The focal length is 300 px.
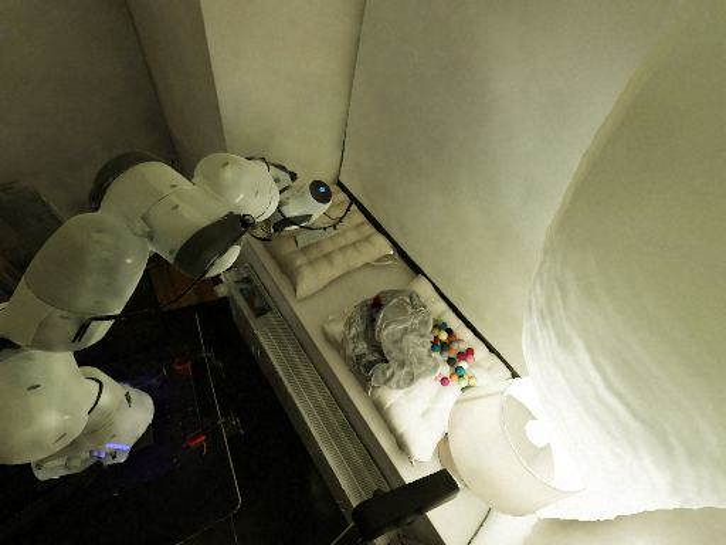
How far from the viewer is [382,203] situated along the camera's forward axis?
1.170 metres

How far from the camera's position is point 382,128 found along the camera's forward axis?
1.008 meters

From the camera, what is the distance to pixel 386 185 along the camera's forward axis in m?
1.106

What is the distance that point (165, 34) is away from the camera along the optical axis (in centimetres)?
100.2

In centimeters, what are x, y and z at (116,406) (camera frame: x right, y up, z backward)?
(-49.5, -26.9, -61.1)

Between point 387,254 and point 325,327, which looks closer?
point 325,327

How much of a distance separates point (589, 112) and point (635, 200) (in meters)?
0.369

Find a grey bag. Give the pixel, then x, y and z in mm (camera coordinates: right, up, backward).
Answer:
(400,348), at (107, -216, -863)

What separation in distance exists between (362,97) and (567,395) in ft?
3.310

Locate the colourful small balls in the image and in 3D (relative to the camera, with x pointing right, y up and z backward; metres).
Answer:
(443,341), at (0.246, -0.211, -0.932)

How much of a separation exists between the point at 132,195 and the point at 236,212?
13.8 centimetres

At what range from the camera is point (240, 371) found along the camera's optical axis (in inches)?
61.74

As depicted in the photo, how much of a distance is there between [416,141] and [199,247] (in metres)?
0.725

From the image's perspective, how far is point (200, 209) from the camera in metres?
0.434

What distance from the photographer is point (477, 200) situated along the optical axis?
0.828m

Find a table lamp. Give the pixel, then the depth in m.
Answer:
(481,432), 0.596 m

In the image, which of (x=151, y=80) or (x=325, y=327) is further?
(x=151, y=80)

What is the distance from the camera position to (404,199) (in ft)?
3.467

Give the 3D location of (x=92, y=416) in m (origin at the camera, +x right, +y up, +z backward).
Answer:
(-0.490, -0.261, -0.551)

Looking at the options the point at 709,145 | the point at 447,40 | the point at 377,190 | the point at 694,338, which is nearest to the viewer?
the point at 709,145
